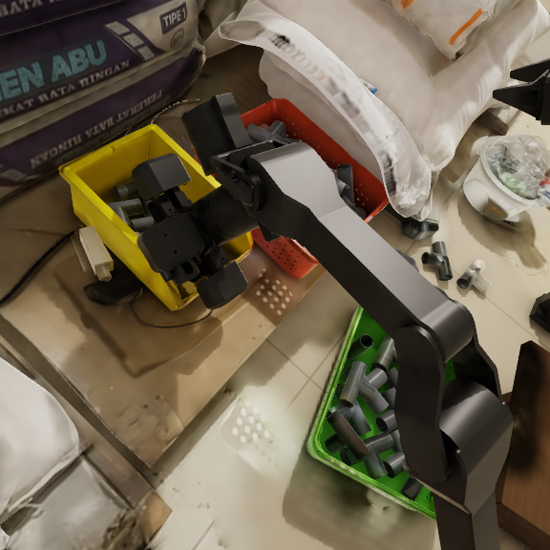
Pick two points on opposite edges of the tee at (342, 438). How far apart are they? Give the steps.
Actual span ≈ 4.5 cm
Edge pixels: (328, 450), (354, 430)
Span in the image = √((354 − 328)² + (450 − 430)²) = 33 px
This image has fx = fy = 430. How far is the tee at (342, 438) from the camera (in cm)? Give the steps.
Depth = focal length × actual span ÷ span in the image = 430 × 4.5 ÷ 33 = 58.6 cm
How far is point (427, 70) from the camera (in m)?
0.640
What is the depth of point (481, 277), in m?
0.820
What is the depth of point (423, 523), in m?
0.584
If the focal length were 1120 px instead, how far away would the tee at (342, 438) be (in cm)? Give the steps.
Depth = focal length × actual span ÷ span in the image = 1120 × 4.5 ÷ 33 = 152.7 cm
